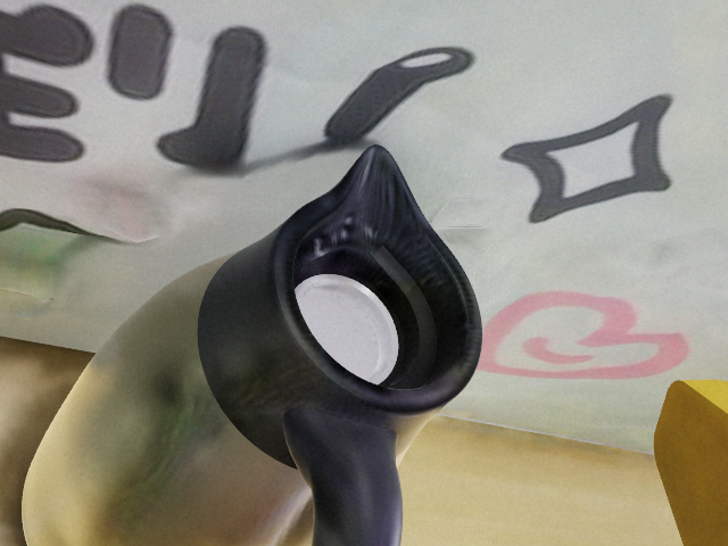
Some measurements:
Which object has the greater depth, pixel (511, 520) or the stainless steel kettle @ (206, 410)? Answer: pixel (511, 520)
Find the real distance, not the image one, between the stainless steel kettle @ (206, 410) and pixel (510, 339). Measure in cm. Answer: 21.4 cm
What distance is there between pixel (122, 505) and pixel (345, 48)? Measure in cm. Answer: 18.0 cm
Pixel (510, 339) — depth? Measure in cm. Answer: 40.6 cm
Guess how far pixel (126, 222) is from the lens. Measure in cm. Answer: 26.7 cm
Quick one: depth of pixel (122, 505)? Measure in cm. Answer: 26.9 cm
Camera distance of pixel (345, 48)? Measure in cm. Answer: 20.9 cm
